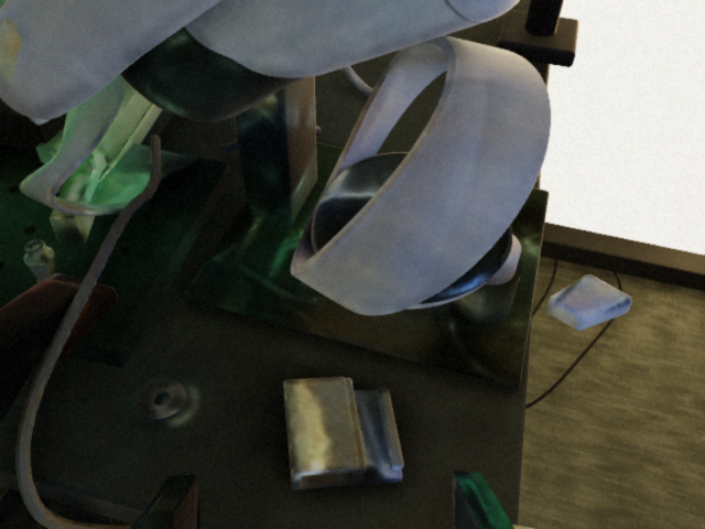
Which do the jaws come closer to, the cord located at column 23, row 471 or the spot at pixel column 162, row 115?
the cord located at column 23, row 471
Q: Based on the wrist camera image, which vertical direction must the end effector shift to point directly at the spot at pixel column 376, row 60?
up
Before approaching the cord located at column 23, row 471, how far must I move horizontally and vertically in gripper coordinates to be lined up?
left 4.4 in / down 0.6 in
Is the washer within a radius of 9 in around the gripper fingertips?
yep
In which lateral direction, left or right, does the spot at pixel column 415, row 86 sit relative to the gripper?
right
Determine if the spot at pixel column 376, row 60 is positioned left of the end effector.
nope
